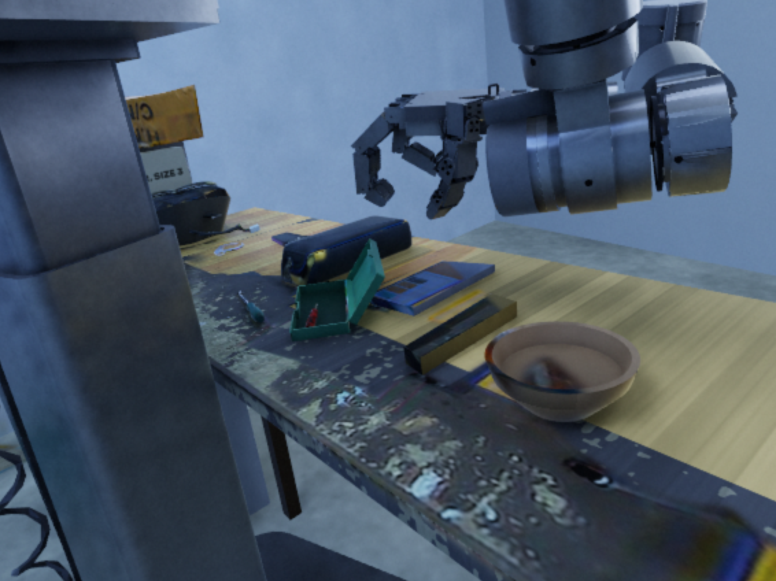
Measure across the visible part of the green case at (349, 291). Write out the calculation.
True size ≈ 12.8 cm
Edges: (290, 332), (382, 270)
Size in the image = √((382 − 290)² + (332 − 270)²) = 111 px
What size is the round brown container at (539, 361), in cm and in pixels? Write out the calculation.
True size ≈ 10.8 cm
Edges: (489, 371), (637, 371)
Size in the image = 637 − 489 = 148 px
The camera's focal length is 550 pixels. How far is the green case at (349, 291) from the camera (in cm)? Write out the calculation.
Distance from the camera = focal length × true size ÷ size in the image = 550 × 12.8 ÷ 111 = 63.4 cm
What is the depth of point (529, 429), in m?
0.43
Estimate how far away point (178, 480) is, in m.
0.52
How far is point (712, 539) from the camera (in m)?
0.32
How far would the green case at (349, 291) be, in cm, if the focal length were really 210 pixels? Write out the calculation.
Distance from the camera = focal length × true size ÷ size in the image = 210 × 12.8 ÷ 111 = 24.2 cm
